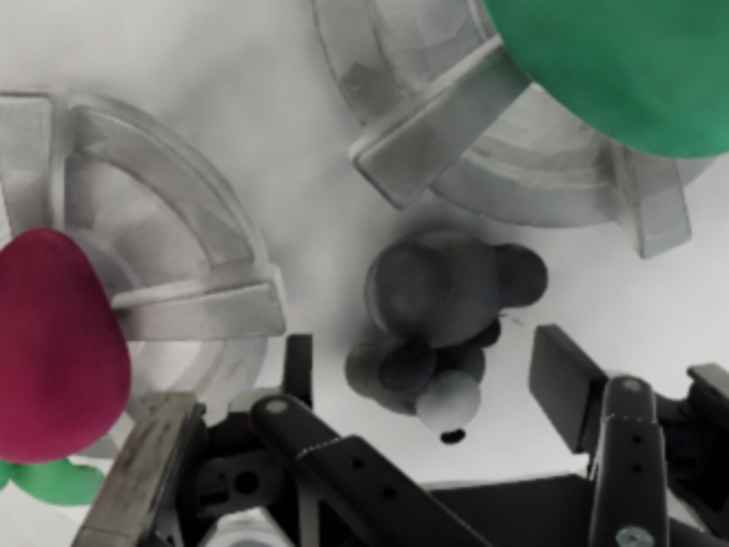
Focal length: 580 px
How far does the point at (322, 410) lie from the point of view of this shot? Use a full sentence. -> From where the picture was taken, the point at (322, 410) is about 199mm away.
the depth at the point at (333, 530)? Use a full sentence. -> The image puts the point at (333, 530) at a depth of 97mm.
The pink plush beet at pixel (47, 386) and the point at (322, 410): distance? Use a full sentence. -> The direct distance between the pink plush beet at pixel (47, 386) and the point at (322, 410) works out to 103mm.
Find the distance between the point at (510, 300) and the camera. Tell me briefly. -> The camera is separated from the point at (510, 300) by 152mm.
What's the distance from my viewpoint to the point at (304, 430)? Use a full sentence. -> Seen from the camera, the point at (304, 430) lies at a depth of 107mm.
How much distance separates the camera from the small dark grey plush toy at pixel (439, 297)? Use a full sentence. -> Measured from the camera, the small dark grey plush toy at pixel (439, 297) is 134mm away.
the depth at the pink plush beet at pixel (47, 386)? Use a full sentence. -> Seen from the camera, the pink plush beet at pixel (47, 386) lies at a depth of 115mm.
